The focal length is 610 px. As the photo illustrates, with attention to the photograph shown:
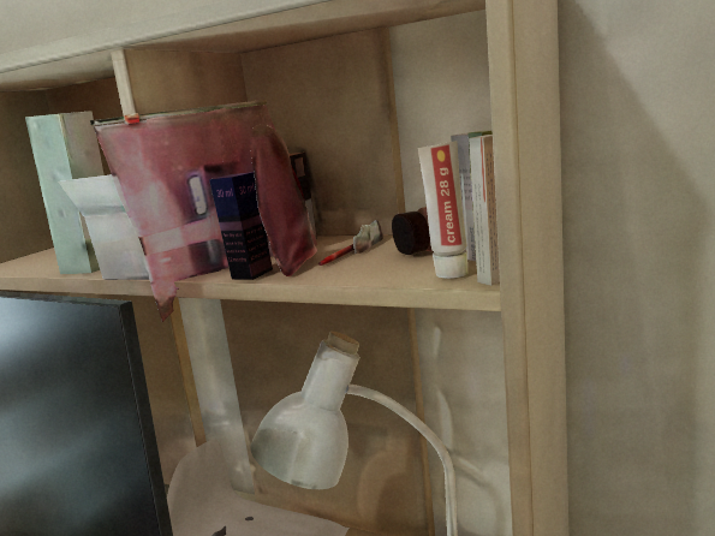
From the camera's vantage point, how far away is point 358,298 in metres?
0.579

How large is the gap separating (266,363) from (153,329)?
22.7 centimetres

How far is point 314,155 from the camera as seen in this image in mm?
796

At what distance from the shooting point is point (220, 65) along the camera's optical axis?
30.03 inches

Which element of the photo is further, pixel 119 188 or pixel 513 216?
pixel 119 188

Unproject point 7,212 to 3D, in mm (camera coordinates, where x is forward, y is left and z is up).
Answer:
(912, 536, 86)

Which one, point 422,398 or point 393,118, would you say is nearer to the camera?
point 393,118

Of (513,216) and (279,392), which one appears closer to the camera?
(513,216)

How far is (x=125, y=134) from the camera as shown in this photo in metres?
0.612

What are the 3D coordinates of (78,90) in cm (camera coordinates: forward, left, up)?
(93.7, 43.7, 27.8)

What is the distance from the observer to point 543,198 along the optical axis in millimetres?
592

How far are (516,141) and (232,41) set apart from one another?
367mm

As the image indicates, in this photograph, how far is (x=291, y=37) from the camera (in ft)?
2.349

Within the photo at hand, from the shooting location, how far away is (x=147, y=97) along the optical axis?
2.134 ft

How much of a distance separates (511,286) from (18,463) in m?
0.550

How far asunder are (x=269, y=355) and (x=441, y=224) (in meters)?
0.461

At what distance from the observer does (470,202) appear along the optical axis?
0.599 meters
